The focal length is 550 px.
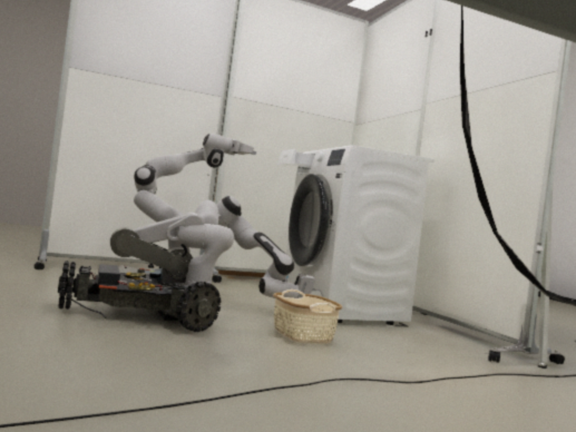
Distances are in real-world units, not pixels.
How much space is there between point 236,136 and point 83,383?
2.42m

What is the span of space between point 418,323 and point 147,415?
1916 millimetres

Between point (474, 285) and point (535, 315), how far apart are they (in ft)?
1.22

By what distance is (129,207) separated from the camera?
350.8cm

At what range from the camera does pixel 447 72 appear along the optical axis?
297.8 cm

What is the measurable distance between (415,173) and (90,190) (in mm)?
1964

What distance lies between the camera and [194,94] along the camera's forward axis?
3.60m

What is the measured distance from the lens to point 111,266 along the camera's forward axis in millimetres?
2369

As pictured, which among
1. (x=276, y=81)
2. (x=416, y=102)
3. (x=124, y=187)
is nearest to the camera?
(x=416, y=102)

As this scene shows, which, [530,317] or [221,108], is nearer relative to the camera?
[530,317]

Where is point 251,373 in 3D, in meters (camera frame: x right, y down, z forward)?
(-0.113, 0.486, 1.702)

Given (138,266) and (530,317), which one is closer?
(530,317)

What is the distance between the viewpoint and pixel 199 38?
3595 millimetres

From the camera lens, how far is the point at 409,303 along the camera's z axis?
109.26 inches

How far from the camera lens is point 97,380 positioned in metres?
1.49

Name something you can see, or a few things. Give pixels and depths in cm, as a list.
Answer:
- beige basket (289,313): 217.4 cm

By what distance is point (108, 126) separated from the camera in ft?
11.27

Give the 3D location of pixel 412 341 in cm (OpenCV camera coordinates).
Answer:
(55.7, 56.0, 244.8)
